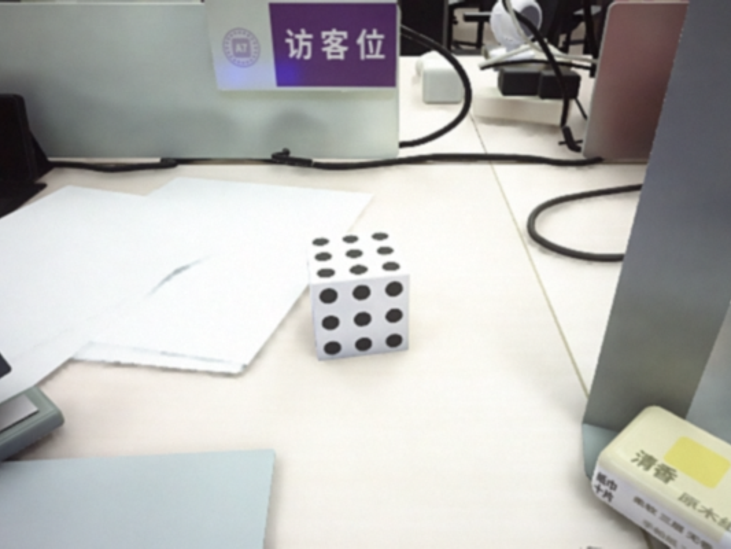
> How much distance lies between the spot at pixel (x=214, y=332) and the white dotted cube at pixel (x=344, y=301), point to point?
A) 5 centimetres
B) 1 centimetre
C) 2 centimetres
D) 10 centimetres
D) 10 centimetres
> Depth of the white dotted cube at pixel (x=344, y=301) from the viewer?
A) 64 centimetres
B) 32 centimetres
B) 32 centimetres
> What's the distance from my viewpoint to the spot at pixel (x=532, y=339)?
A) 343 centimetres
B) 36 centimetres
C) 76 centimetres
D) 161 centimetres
B) 36 centimetres
